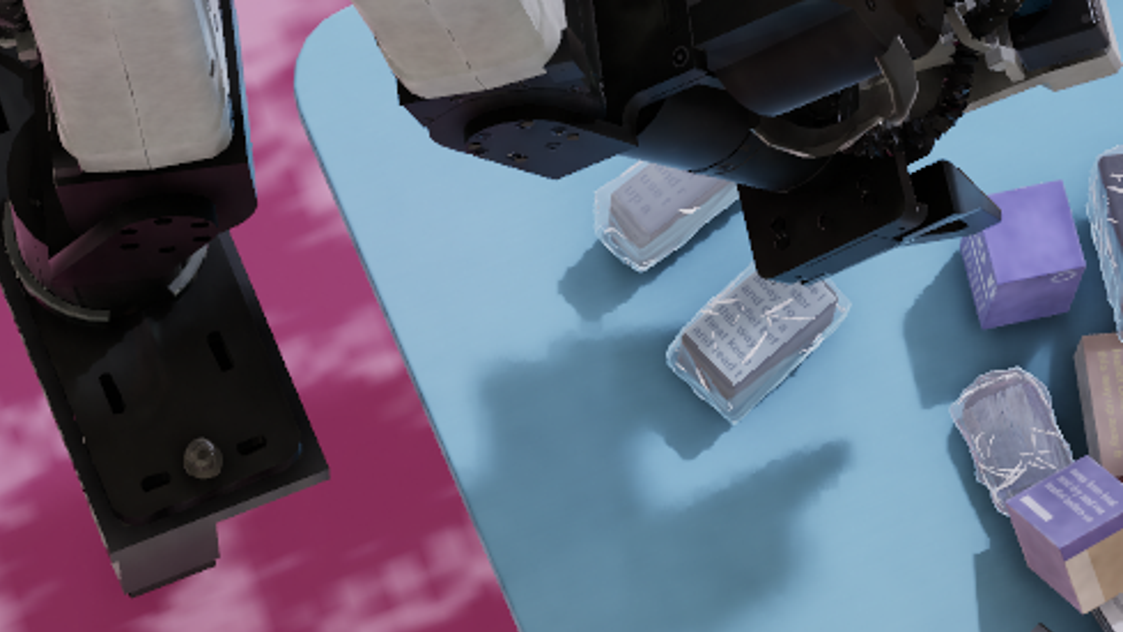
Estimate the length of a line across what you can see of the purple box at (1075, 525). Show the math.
Physical size ≈ 5.2 cm
Edges: (1047, 476), (1116, 596)
Apparent size = √((1116 - 1047)² + (596 - 476)²) = 138 px
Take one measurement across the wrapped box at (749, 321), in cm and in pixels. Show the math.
Physical size ≈ 4.0 cm
Edges: (721, 292), (794, 369)
Apparent size = √((794 - 721)² + (369 - 292)²) = 106 px
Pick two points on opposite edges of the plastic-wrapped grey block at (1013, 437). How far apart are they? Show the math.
Physical size ≈ 3.3 cm
Edges: (971, 455), (1056, 420)
Apparent size = √((1056 - 971)² + (455 - 420)²) = 92 px
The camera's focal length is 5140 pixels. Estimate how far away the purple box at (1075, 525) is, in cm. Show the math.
Depth = focal length × physical size / apparent size = 5140 × 5.2 / 138 = 193.7 cm
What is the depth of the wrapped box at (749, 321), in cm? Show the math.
Depth = focal length × physical size / apparent size = 5140 × 4.0 / 106 = 194.0 cm
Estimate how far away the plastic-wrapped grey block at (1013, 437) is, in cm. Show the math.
Depth = focal length × physical size / apparent size = 5140 × 3.3 / 92 = 184.4 cm
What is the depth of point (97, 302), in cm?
175.0
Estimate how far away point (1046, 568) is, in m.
1.849
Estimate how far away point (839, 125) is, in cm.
168.0
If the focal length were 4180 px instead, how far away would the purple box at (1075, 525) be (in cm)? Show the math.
Depth = focal length × physical size / apparent size = 4180 × 5.2 / 138 = 157.5 cm
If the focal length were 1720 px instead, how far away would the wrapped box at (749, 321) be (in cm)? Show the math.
Depth = focal length × physical size / apparent size = 1720 × 4.0 / 106 = 64.9 cm
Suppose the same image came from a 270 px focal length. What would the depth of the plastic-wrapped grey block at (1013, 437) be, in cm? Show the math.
Depth = focal length × physical size / apparent size = 270 × 3.3 / 92 = 9.7 cm
